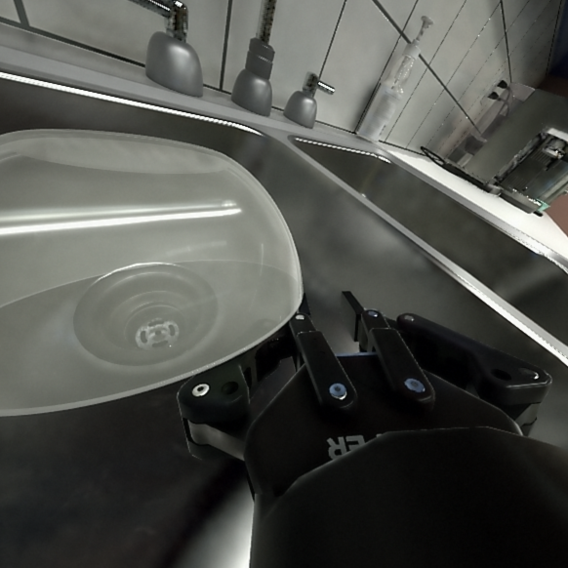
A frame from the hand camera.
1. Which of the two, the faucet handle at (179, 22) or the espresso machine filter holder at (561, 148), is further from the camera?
the espresso machine filter holder
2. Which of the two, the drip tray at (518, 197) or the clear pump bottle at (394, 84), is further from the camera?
the drip tray
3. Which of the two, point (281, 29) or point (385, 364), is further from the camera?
point (281, 29)
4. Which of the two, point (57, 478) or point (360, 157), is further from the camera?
point (360, 157)
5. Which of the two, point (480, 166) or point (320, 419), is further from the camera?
point (480, 166)
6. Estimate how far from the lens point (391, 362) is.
8.0 cm
